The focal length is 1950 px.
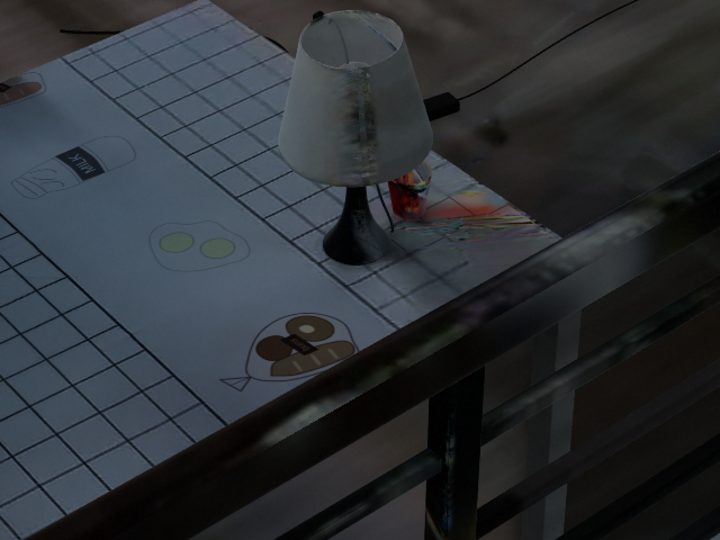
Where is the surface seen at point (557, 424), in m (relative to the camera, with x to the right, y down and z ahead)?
(0.306, 0.240, 3.018)

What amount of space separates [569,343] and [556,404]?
0.376 ft

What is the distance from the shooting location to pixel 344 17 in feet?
8.950

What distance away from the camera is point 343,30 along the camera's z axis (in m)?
2.750

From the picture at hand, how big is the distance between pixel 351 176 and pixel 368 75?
0.484 feet

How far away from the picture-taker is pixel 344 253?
2.859 m

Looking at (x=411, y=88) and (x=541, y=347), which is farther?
(x=541, y=347)

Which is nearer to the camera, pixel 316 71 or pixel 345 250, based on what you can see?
pixel 316 71

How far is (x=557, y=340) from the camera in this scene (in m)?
2.898

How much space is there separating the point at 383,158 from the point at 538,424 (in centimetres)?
58.8

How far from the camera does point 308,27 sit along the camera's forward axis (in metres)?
2.699

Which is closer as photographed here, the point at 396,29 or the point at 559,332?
the point at 396,29

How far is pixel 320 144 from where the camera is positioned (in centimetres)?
267.1

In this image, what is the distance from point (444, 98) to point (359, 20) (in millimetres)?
1837

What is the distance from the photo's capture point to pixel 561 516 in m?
3.173

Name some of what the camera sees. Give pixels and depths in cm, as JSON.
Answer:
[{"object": "table lamp", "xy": [362, 132], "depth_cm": 264.9}, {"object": "power brick", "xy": [448, 101], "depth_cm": 454.8}]

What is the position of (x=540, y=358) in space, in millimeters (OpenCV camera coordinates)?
(273, 134, 2951)

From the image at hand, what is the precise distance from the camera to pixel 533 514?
315.8cm
